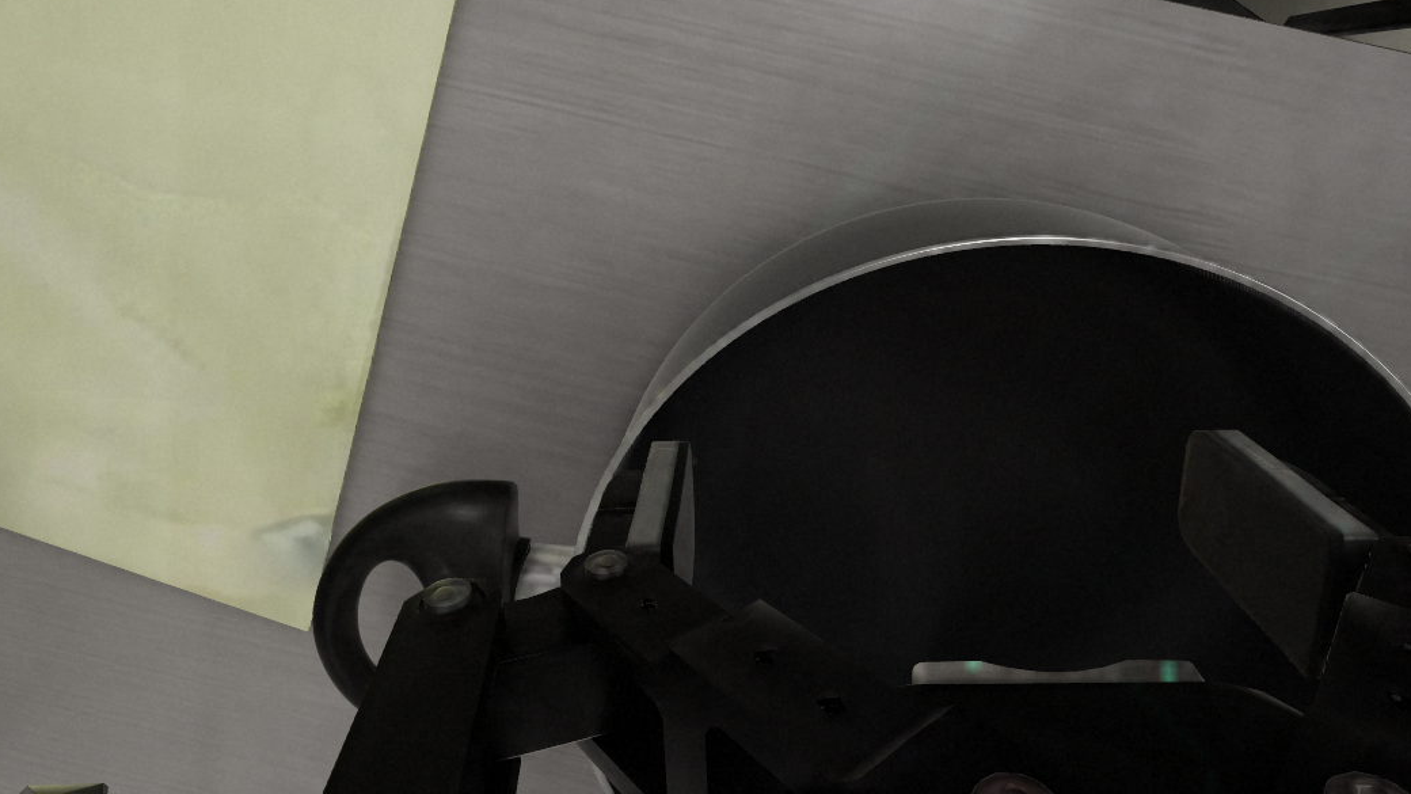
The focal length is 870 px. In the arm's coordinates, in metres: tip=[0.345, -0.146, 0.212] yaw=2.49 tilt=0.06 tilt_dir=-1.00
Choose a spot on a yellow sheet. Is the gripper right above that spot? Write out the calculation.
Yellow sheet: pixel (92, 311)
Where the gripper would land: (862, 269)
Gap right in the image ≈ -0.299 m
Gap up in the image ≈ -0.015 m
Image right, in the arm's axes = (cos(yaw), sin(yaw)) = (cos(2.49), sin(2.49)) = (-0.795, 0.606)
Image up, in the arm's axes = (-sin(yaw), cos(yaw)) = (-0.606, -0.795)
Move = gap right × image right + gap up × image up = -0.299 × (-0.795, 0.606) + (-0.015) × (-0.606, -0.795) = (0.247, -0.169) m
Target = tip + move = (0.345, -0.146) + (0.247, -0.169) = (0.592, -0.315) m
Distance to move = √(0.247² + (-0.169)²) = 0.299 m
Lined up (within 0.02 m)? 0.299 ≥ 0.02, so no
